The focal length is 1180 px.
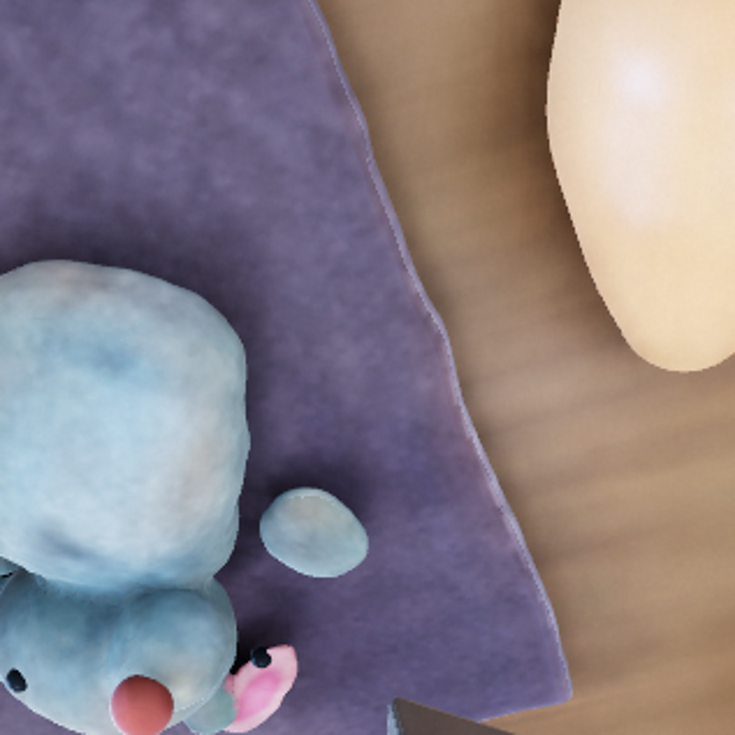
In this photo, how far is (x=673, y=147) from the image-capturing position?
0.103 m

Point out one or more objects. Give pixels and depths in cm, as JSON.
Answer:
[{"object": "blue grey plush mouse", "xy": [105, 536], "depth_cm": 12.5}]

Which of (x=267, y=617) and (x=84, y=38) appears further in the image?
(x=267, y=617)

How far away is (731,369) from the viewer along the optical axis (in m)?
0.155

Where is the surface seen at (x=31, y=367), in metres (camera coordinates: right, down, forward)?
(-0.034, 0.000, 0.118)

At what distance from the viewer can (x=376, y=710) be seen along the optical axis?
0.576 feet

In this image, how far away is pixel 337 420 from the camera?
0.146 m

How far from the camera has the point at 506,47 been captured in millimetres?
129

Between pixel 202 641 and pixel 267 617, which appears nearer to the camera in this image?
pixel 202 641

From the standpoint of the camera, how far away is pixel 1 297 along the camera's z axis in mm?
120

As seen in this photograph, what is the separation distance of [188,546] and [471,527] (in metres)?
0.043

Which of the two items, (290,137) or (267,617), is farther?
(267,617)

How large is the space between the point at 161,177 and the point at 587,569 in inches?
3.37

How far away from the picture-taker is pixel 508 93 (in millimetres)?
132

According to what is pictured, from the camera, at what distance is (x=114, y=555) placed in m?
0.128

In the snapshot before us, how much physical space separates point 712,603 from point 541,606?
0.092 ft

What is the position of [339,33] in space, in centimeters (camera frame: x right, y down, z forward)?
(-0.3, -3.5, 12.6)

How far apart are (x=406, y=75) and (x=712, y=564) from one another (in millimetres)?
86
